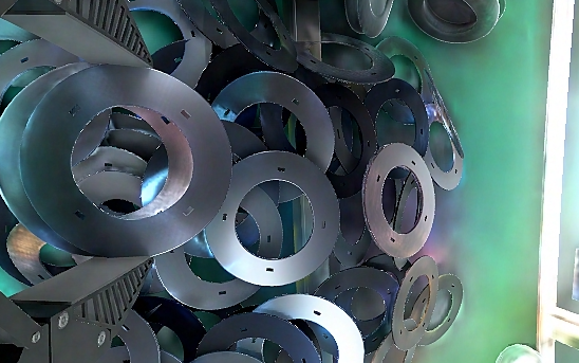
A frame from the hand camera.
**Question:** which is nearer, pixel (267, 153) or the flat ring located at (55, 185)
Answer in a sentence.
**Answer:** The nearer one is the flat ring located at (55, 185).

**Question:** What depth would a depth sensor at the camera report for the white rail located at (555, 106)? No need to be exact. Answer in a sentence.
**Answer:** It's roughly 51 cm from the lens.

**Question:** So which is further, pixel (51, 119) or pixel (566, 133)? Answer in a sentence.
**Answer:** I think pixel (566, 133).

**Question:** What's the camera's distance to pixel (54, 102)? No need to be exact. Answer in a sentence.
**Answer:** It's 16 cm away.

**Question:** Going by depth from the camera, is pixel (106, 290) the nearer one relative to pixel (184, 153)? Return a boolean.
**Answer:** True

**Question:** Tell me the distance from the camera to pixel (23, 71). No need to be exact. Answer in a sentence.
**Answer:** That's 24 cm.

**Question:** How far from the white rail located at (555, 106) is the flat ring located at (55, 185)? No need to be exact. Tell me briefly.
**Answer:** About 61 cm, straight-line.

